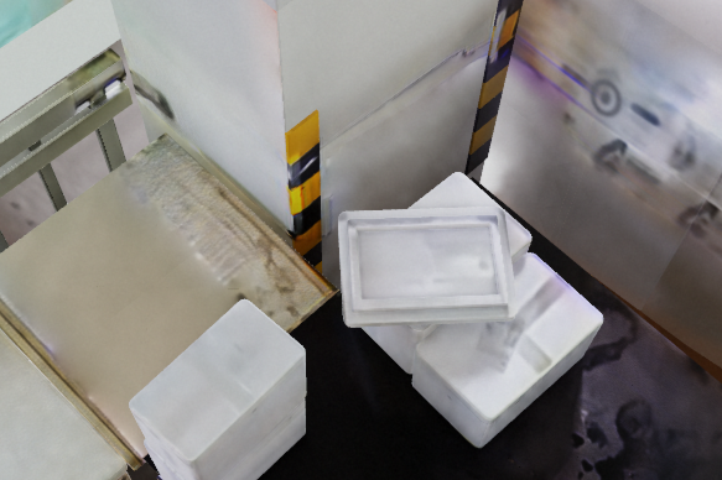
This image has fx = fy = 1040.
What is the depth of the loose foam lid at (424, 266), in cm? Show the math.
True size ≈ 34.2 cm
Endpoints: (340, 269), (511, 263)
Size in pixels = √((511 - 340)² + (269 - 263)²) = 171 px
Depth = focal length × true size / size in pixels = 1040 × 34.2 / 171 = 208.0 cm
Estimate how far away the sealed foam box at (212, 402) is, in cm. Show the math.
True size ≈ 31.7 cm
Endpoints: (159, 455), (285, 332)
Size in pixels = √((285 - 159)² + (455 - 332)²) = 176 px
Depth = focal length × true size / size in pixels = 1040 × 31.7 / 176 = 187.3 cm
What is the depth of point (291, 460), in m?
2.148
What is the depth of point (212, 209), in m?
2.400
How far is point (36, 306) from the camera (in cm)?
228.1
